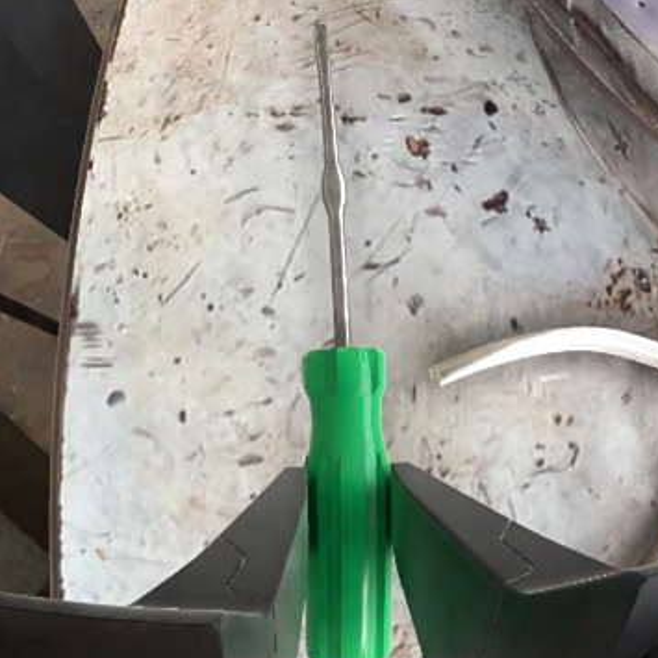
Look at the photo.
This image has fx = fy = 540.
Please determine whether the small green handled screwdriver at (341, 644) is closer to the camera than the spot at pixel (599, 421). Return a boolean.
True
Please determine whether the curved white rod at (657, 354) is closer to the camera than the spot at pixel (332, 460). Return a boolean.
False
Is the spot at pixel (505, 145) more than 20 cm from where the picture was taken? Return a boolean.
False
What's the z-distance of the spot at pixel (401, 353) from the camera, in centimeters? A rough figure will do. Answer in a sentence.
The camera sees the spot at pixel (401, 353) at a depth of 14 cm.
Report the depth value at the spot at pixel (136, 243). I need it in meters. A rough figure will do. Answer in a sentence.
From where the picture was taken, the spot at pixel (136, 243) is about 0.14 m away.
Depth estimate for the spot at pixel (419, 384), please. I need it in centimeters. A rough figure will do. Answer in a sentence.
From the lens, the spot at pixel (419, 384) is about 14 cm away.
